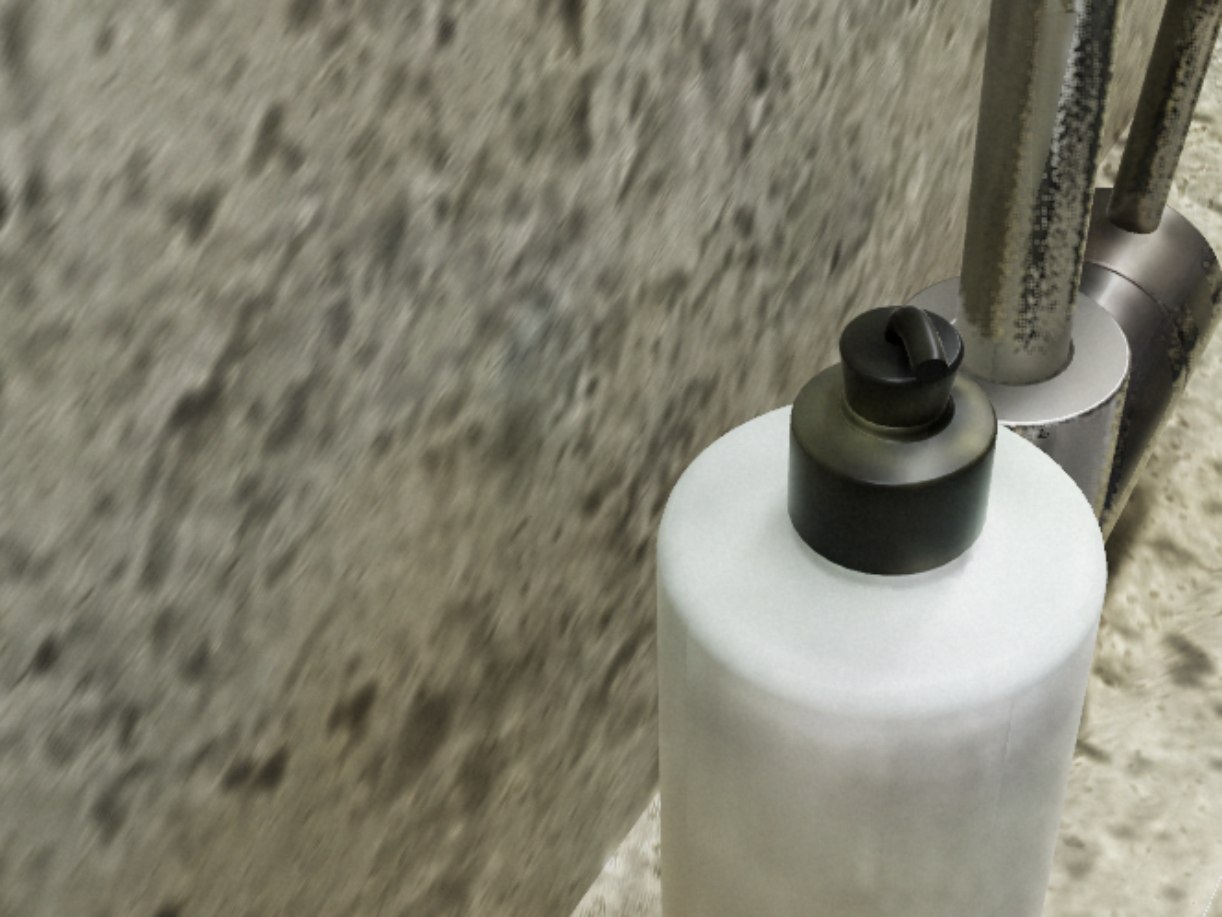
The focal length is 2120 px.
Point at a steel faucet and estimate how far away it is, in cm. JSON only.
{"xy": [1027, 137], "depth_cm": 38.0}
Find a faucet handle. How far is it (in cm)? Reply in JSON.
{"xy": [1171, 94], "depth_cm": 46.2}
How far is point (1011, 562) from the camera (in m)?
0.28
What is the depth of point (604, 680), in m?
0.42
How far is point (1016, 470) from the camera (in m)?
0.29
